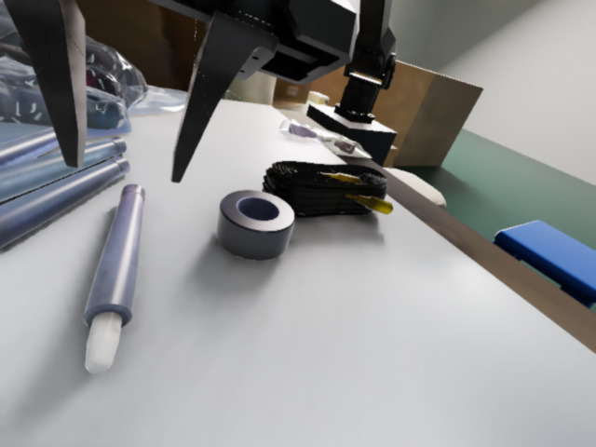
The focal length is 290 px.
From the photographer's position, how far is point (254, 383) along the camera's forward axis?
4.75 inches

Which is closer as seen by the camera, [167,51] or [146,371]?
[146,371]

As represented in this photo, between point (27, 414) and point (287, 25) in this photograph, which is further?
point (287, 25)

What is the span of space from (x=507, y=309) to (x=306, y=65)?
214 millimetres

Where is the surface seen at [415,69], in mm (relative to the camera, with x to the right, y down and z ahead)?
(558, -731, 1390)

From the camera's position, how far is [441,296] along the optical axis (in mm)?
199

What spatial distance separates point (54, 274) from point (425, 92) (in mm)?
1557

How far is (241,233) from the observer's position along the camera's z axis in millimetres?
169

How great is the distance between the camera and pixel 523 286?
0.251 metres

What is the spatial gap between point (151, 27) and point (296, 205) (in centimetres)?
84.8

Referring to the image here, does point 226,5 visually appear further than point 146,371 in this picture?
Yes

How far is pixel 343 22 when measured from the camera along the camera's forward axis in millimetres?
135

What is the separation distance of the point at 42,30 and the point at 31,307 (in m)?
0.108

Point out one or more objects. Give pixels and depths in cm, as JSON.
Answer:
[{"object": "yellow tipped cable", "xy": [296, 182], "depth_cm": 21.6}, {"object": "blue-purple cylinder", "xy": [111, 308], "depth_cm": 11.5}, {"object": "small clear bag", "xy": [314, 137], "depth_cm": 39.8}, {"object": "clear plastic bag", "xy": [171, 99], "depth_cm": 37.9}]

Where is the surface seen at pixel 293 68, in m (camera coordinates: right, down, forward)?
(-0.003, -0.098, 0.186)

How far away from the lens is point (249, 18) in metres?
0.137

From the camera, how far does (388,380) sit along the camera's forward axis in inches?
5.41

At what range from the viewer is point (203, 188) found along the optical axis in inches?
9.24
